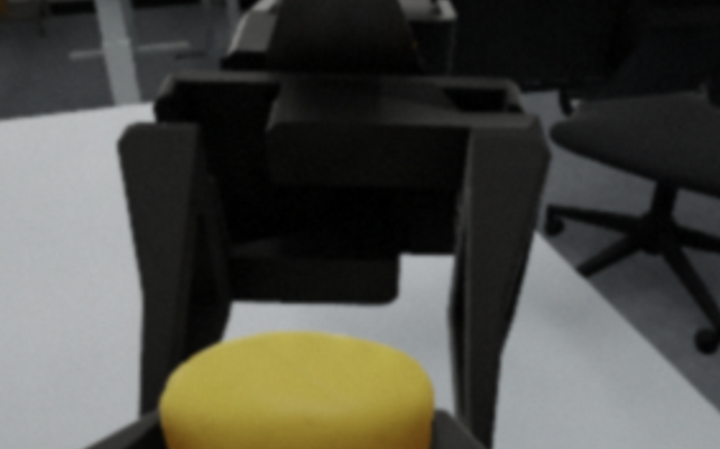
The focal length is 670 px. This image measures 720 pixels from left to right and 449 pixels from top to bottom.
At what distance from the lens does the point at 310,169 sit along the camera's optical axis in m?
0.176

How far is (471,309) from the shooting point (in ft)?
0.463

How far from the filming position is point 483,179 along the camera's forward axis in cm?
15.5

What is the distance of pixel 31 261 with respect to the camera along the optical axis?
560mm

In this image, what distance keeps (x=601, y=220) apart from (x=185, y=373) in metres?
1.808

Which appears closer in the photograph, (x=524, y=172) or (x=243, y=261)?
(x=524, y=172)

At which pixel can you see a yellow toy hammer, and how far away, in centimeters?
(254, 422), 9.2 centimeters

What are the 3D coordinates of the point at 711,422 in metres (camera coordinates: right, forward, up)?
(0.214, 0.405, -0.120)

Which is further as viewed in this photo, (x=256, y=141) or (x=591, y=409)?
(x=591, y=409)

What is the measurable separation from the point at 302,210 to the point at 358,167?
0.146 feet

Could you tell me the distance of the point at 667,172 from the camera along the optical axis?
53.59 inches

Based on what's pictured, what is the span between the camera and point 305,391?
0.312 feet

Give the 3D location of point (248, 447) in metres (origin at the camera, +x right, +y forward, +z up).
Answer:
(-0.015, 0.092, -0.030)

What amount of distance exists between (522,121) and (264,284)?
3.61 inches

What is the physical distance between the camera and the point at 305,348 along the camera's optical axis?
0.104m

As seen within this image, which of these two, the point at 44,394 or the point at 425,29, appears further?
the point at 44,394

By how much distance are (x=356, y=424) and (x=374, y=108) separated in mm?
101

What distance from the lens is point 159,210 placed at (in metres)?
0.153
